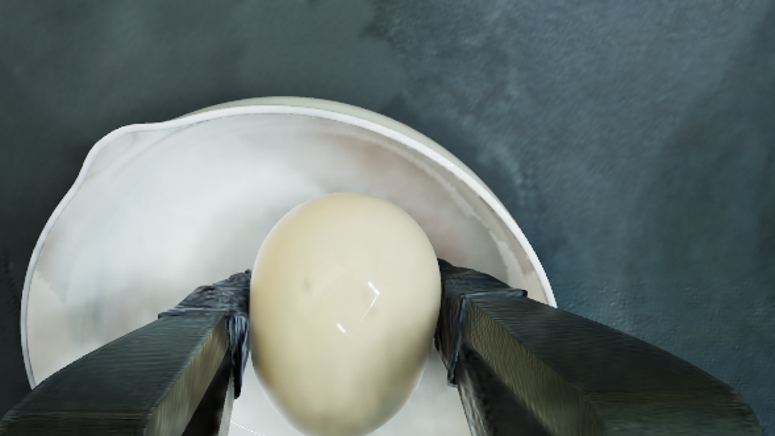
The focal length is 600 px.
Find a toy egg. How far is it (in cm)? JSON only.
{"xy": [376, 264], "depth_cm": 10.9}
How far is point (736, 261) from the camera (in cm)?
15.9
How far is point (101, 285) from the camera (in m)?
0.15
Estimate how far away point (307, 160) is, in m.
0.14
